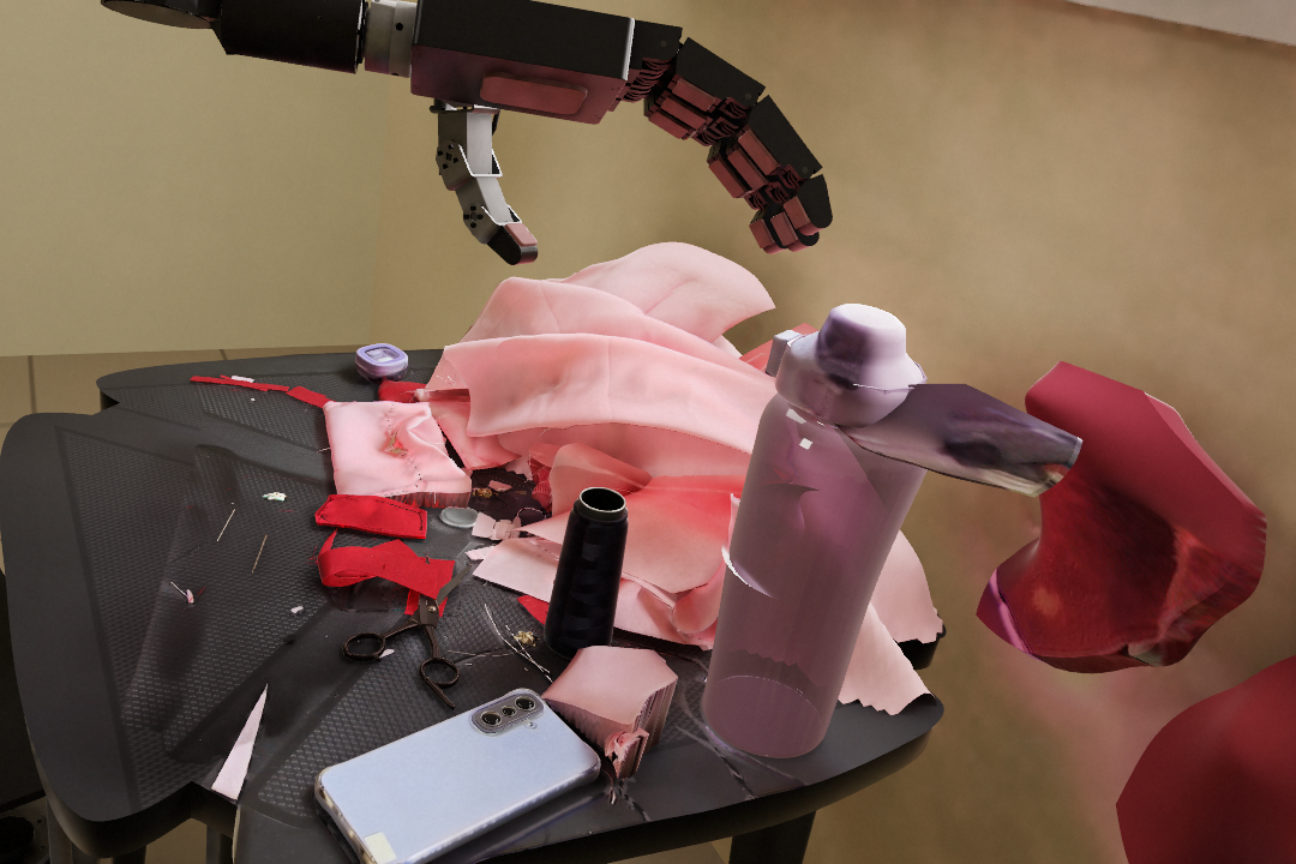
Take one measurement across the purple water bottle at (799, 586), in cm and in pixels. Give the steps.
Physical size ≈ 9.8 cm
Opposite edges: (723, 557), (866, 612)
Apparent size = √((866 − 723)² + (612 − 557)²) = 153 px
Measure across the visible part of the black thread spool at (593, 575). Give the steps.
Physical size ≈ 4.6 cm
Opposite edges: (557, 570), (620, 580)
Apparent size = √((620 − 557)² + (580 − 570)²) = 64 px
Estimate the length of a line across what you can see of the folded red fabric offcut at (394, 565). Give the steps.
Physical size ≈ 10.1 cm
Opposite edges: (316, 556), (443, 572)
Apparent size = √((443 − 316)² + (572 − 556)²) = 128 px
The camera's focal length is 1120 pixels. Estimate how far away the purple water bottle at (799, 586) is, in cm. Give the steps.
Depth = focal length × physical size ÷ apparent size = 1120 × 9.8 ÷ 153 = 71.7 cm
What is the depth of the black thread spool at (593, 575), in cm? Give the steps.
Depth = focal length × physical size ÷ apparent size = 1120 × 4.6 ÷ 64 = 80.5 cm
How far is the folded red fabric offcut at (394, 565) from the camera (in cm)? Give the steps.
Depth = focal length × physical size ÷ apparent size = 1120 × 10.1 ÷ 128 = 88.4 cm
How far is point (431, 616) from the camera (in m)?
0.847
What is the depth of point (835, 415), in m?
0.672
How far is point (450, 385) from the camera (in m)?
1.153
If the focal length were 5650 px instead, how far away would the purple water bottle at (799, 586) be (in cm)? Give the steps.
Depth = focal length × physical size ÷ apparent size = 5650 × 9.8 ÷ 153 = 361.9 cm
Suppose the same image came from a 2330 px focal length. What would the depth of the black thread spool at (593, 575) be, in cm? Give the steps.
Depth = focal length × physical size ÷ apparent size = 2330 × 4.6 ÷ 64 = 167.5 cm
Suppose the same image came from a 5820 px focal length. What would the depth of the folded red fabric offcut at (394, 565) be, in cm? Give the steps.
Depth = focal length × physical size ÷ apparent size = 5820 × 10.1 ÷ 128 = 459.2 cm
